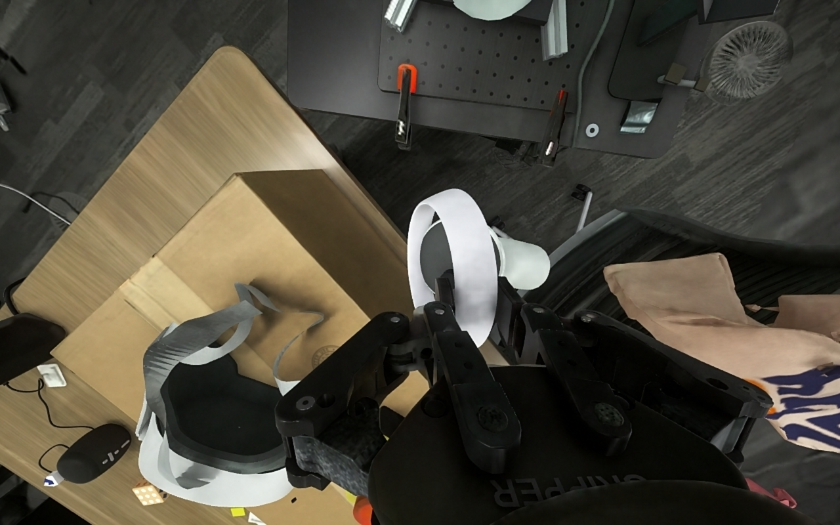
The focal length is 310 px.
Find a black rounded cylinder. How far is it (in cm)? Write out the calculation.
Location: (73, 466)
Edges: (74, 442), (99, 475)
Apparent size = √((99 − 74)² + (475 − 442)²) = 41 px
Physical size ≈ 9.3 cm
Distance from the camera = focal length × physical size / apparent size = 310 × 9.3 / 41 = 70.3 cm
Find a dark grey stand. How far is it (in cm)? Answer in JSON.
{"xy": [641, 63], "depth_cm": 44.6}
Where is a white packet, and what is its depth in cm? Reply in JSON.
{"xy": [58, 378], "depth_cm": 71.3}
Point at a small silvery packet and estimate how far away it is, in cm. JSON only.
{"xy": [636, 121], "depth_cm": 46.9}
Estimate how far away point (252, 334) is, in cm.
36.4
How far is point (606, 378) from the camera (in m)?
0.116
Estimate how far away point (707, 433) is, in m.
0.079
